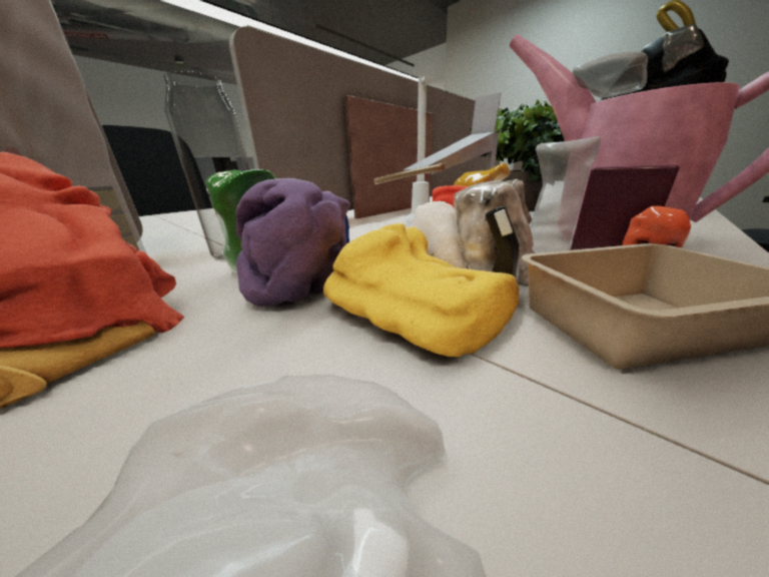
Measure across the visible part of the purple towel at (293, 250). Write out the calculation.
Physical span ≈ 11.5 cm
Edge pixels: (293, 178), (293, 301)
Span in the image = 301 - 178 = 123 px
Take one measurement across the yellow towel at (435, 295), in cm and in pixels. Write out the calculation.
Physical span ≈ 13.9 cm
Edge pixels: (341, 249), (502, 329)
Span in the image = √((502 - 341)² + (329 - 249)²) = 180 px
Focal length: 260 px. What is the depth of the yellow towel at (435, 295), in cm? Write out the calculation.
Depth = focal length · physical span / span in the image = 260 · 13.9 / 180 = 20.1 cm
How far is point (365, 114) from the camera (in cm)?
63.0
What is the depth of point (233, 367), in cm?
17.2
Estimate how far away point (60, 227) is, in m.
0.182
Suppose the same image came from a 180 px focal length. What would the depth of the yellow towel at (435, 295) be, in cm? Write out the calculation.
Depth = focal length · physical span / span in the image = 180 · 13.9 / 180 = 13.9 cm
